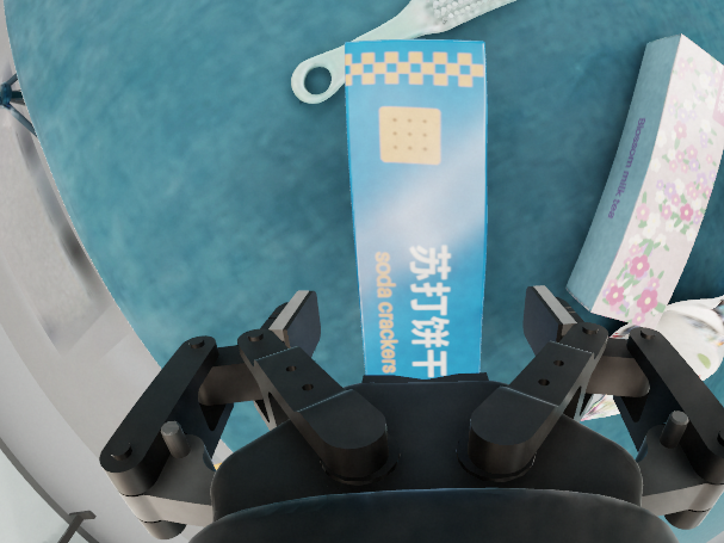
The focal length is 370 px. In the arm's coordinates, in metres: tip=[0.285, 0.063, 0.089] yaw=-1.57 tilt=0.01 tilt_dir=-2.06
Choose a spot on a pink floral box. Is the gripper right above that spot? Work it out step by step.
Pink floral box: at (632, 239)
Going straight down, the gripper lands at: (418, 247)
Gap right in the picture ≈ 0.129 m
Gap up in the picture ≈ 0.015 m
Picture right, in the arm's axes = (cos(yaw), sin(yaw)) = (cos(-1.57), sin(-1.57)) = (0.001, -1.000)
Picture up, in the arm's axes = (-sin(yaw), cos(yaw)) = (1.000, 0.001)
Move = gap right × picture right + gap up × picture up = 0.129 × (0.001, -1.000) + 0.015 × (1.000, 0.001) = (0.015, -0.129) m
Target = tip + move = (0.285, 0.063) + (0.015, -0.129) = (0.300, -0.066) m
Distance to move = √(0.015² + (-0.129)²) = 0.130 m
Lined up (within 0.02 m)? 0.130 ≥ 0.02, so no
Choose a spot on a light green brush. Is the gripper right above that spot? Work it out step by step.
Light green brush: at (471, 2)
Going straight down, the gripper lands at: (418, 247)
Gap right in the picture ≈ 0.037 m
Gap up in the picture ≈ 0.157 m
Picture right, in the arm's axes = (cos(yaw), sin(yaw)) = (cos(-1.57), sin(-1.57)) = (0.001, -1.000)
Picture up, in the arm's axes = (-sin(yaw), cos(yaw)) = (1.000, 0.001)
Move = gap right × picture right + gap up × picture up = 0.037 × (0.001, -1.000) + 0.157 × (1.000, 0.001) = (0.157, -0.037) m
Target = tip + move = (0.285, 0.063) + (0.157, -0.037) = (0.442, 0.026) m
Distance to move = √(0.157² + (-0.037)²) = 0.161 m
Lined up (within 0.02 m)? 0.161 ≥ 0.02, so no
